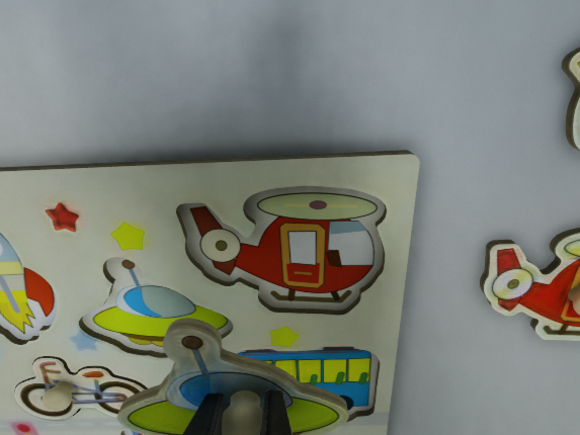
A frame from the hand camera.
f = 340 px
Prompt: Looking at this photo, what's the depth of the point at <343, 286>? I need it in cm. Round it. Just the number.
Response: 15

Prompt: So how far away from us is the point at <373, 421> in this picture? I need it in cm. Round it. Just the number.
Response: 19

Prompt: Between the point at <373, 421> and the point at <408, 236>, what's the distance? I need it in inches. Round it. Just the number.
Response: 4

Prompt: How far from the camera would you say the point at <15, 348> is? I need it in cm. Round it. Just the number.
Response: 16

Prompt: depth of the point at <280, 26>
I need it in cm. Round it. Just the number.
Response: 11

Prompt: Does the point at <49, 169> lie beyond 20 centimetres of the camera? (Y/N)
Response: N

